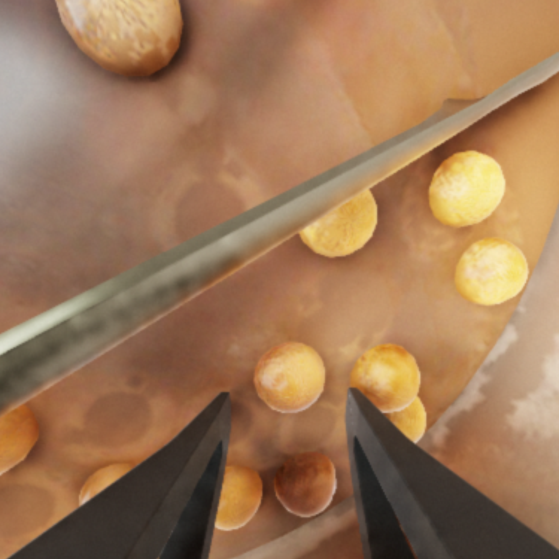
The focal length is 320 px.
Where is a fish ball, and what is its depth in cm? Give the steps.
Position in the image: (292, 367)
Edge pixels: (253, 377), (324, 377)
Apparent size = 324 - 253 = 71 px
Actual size ≈ 2.5 cm
Distance from the camera = focal length · actual size / apparent size = 320 · 2.5 / 71 = 11.3 cm
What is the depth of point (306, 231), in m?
0.099
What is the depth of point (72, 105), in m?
0.082
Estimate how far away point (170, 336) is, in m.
0.105
